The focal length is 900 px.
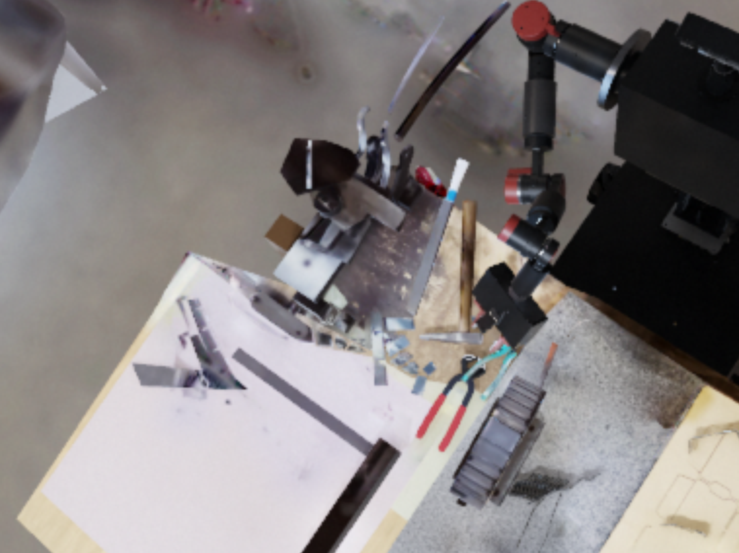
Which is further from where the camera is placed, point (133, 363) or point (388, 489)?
point (133, 363)

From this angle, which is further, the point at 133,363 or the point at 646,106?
the point at 133,363

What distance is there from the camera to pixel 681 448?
176.1cm

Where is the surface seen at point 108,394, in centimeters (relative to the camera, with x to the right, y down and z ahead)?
(-60.6, 27.4, 208.7)

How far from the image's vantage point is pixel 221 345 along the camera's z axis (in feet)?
6.780

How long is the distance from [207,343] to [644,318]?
1.265 m

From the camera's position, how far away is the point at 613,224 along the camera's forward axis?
8.872 feet

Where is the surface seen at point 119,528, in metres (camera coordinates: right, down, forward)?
(-0.546, 0.551, 1.983)

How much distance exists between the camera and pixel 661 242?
8.724 ft

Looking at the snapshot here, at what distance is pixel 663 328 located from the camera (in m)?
2.585

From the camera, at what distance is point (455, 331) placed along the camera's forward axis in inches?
76.48

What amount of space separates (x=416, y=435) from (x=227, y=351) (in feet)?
1.560

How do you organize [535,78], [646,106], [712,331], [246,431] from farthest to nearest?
[712,331]
[246,431]
[535,78]
[646,106]

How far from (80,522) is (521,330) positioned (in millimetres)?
1067

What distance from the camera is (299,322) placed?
2.017 metres

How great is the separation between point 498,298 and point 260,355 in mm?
595

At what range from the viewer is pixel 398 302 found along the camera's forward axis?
6.591 feet
